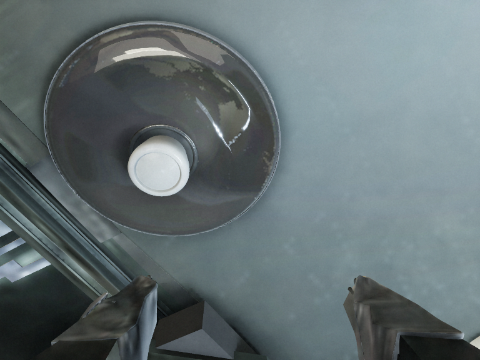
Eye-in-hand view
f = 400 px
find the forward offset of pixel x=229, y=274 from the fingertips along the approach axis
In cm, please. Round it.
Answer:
11 centimeters
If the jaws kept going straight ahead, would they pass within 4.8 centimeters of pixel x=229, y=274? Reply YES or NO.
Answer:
NO
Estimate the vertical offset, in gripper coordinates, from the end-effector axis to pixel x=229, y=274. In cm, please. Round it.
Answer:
Down by 10 centimeters
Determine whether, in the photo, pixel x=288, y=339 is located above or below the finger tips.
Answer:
Below
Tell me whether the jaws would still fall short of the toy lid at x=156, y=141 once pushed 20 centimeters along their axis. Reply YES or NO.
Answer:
NO
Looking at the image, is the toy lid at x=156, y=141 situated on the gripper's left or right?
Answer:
Left
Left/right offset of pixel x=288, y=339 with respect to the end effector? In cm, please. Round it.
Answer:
Right by 3 centimeters
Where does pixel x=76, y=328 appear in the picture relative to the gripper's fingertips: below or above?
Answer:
Below
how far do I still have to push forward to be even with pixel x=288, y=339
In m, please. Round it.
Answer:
0.11 meters
